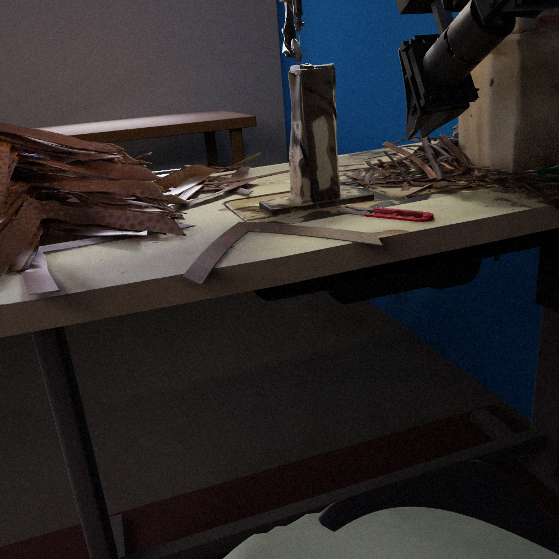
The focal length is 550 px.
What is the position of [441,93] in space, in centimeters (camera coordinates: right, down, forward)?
(20.4, -23.4, 69.5)

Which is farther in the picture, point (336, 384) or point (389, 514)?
point (336, 384)

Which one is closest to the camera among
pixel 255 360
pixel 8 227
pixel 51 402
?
pixel 8 227

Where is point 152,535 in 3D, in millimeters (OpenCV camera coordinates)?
(-271, 546, 1181)

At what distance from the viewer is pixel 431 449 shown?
1.371 meters

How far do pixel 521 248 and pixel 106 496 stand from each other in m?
1.072

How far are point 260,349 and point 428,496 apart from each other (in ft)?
4.464

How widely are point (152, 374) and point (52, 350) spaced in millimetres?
1102

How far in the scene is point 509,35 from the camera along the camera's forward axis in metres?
0.747

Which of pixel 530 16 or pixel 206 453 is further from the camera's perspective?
pixel 206 453

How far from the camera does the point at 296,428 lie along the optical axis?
1499mm

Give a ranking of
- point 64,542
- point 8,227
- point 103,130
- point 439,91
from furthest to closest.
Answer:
point 103,130, point 64,542, point 439,91, point 8,227

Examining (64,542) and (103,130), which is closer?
(64,542)

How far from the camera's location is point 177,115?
2.520 m

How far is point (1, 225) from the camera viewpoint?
2.055 ft

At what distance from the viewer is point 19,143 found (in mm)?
691

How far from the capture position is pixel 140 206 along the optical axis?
0.686 meters

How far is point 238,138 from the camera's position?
7.086ft

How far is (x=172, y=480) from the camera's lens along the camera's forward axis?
134.5cm

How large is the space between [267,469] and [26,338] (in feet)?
4.258

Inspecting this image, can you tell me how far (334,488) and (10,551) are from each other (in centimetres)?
70.7

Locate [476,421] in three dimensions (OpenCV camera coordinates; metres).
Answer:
(0.511, 0.369, 1.437)

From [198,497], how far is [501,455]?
0.677 metres
